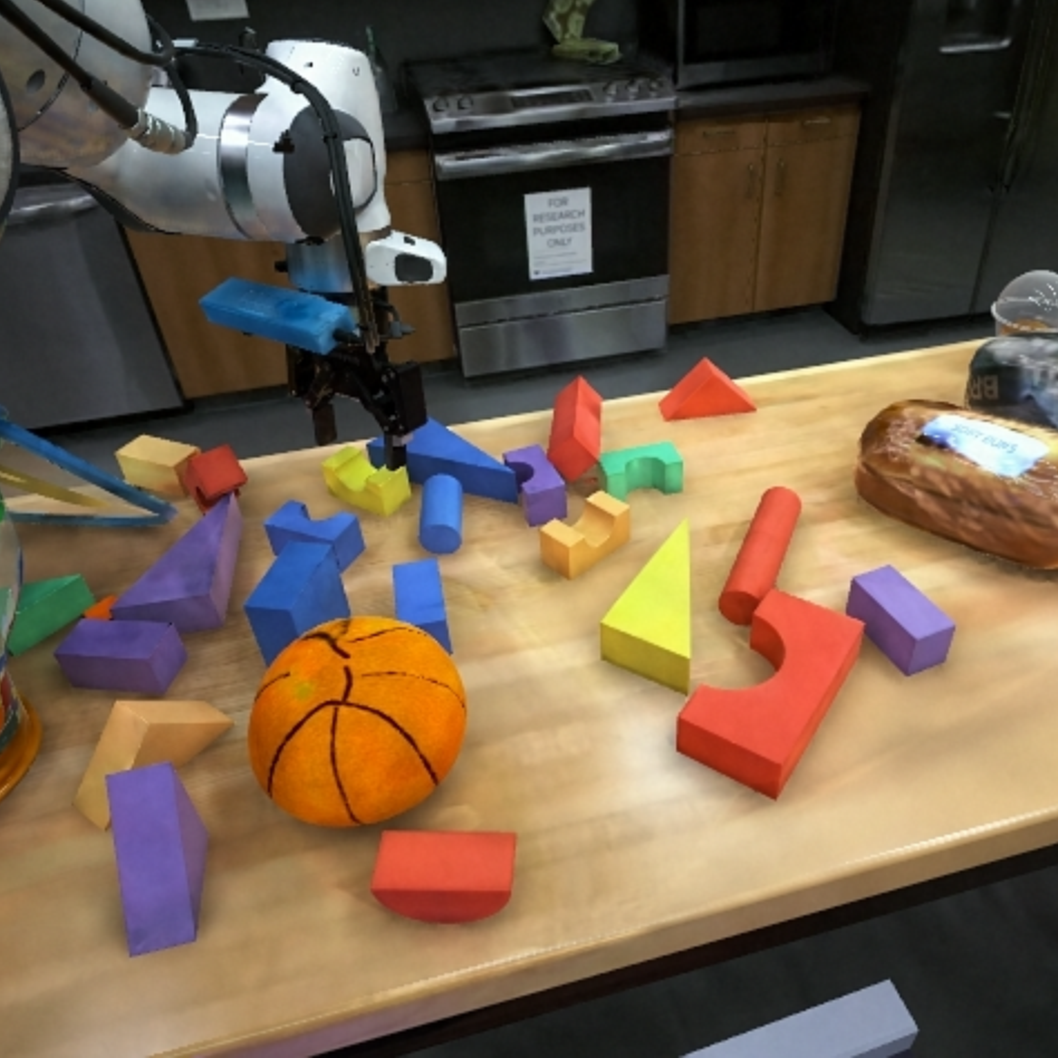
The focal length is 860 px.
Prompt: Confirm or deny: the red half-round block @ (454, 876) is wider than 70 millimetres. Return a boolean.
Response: false

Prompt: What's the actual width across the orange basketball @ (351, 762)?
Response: 129 millimetres

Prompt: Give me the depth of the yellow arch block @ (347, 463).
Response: 829 millimetres

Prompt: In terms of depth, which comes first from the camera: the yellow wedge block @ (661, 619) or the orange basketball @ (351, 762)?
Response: the orange basketball

